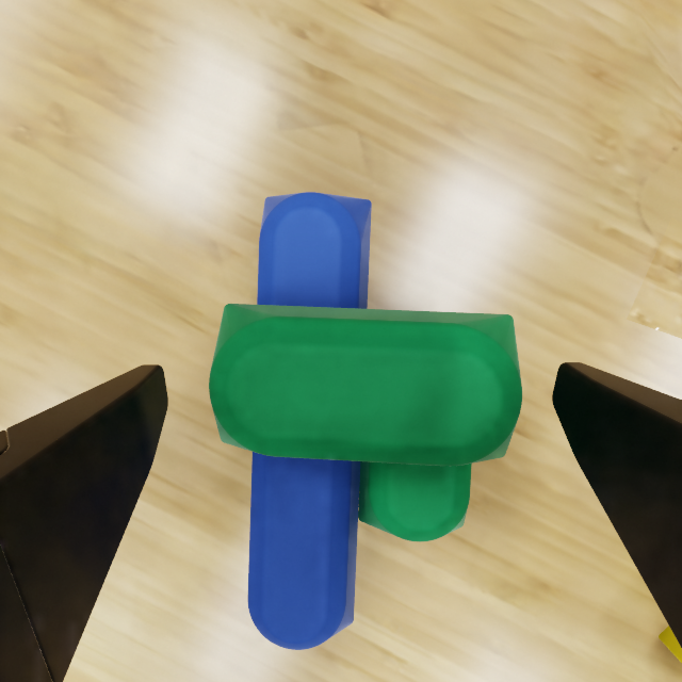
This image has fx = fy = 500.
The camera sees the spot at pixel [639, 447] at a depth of 0.085 meters.
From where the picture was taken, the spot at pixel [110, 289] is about 0.228 meters away.
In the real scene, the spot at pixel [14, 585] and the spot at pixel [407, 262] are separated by 0.185 meters, point to point.
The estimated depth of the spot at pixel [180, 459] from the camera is 0.230 meters.
